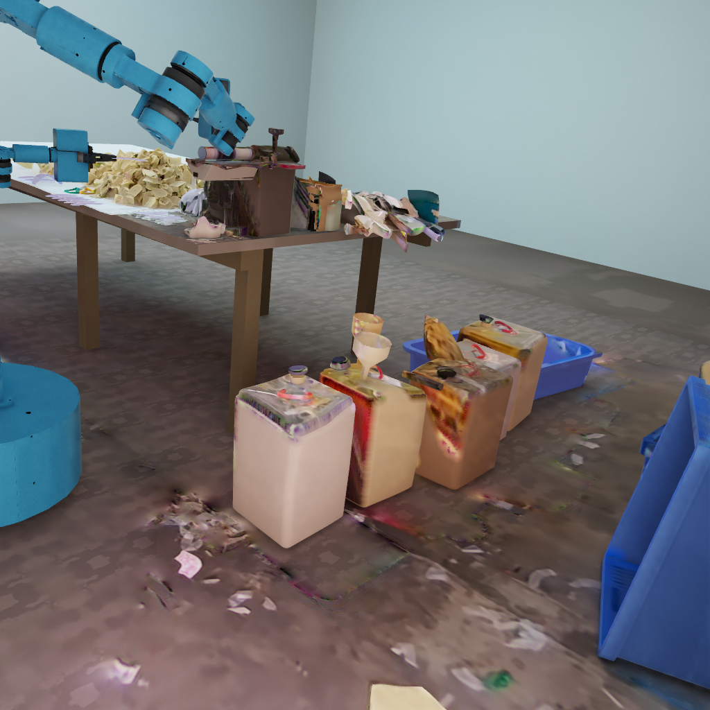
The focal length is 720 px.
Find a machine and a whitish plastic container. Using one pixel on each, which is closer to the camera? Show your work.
Machine: at (263, 177), depth ≈ 213.8 cm
Whitish plastic container: at (279, 413), depth ≈ 181.4 cm
Comparison: 181.4 < 213.8
Closer: whitish plastic container
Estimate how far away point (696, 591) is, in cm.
149.4
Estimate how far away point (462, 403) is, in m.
2.163
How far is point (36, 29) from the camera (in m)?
1.270
